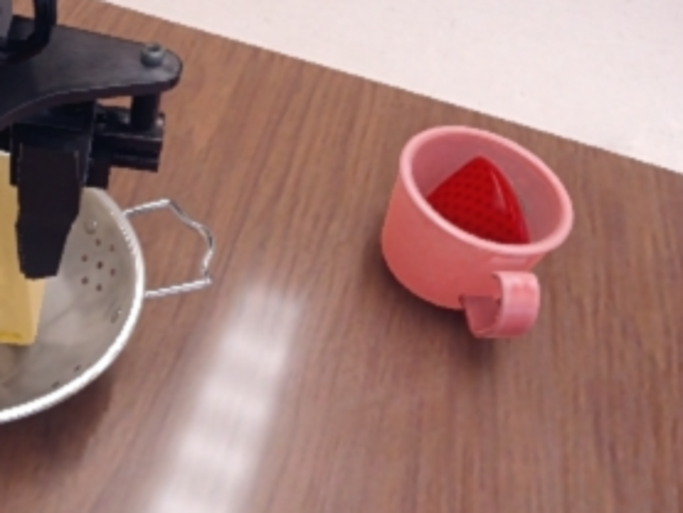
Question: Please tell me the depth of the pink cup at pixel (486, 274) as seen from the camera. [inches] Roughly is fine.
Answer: Roughly 12 inches.

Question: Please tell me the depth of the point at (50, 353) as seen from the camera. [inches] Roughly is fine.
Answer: Roughly 10 inches.

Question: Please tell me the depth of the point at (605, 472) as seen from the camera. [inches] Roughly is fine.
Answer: Roughly 12 inches.

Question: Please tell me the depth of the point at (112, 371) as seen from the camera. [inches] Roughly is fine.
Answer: Roughly 10 inches.

